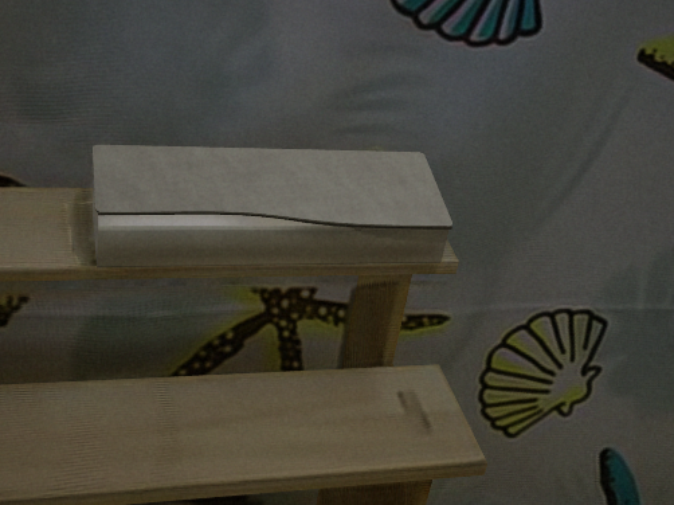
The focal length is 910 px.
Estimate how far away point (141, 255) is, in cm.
38.7
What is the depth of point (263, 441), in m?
0.395
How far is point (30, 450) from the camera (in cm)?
37.1
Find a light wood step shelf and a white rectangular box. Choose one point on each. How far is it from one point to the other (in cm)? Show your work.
Light wood step shelf: at (165, 438), depth ≈ 38.8 cm
White rectangular box: at (261, 211), depth ≈ 39.8 cm
Offset in the image plane ≈ 10.4 cm
Depth offset = 39.8 − 38.8 = 1.0 cm
Total distance = √(offset in the image plane² + depth offset²) = √(10.4² + 1.0²) = 10.4 cm
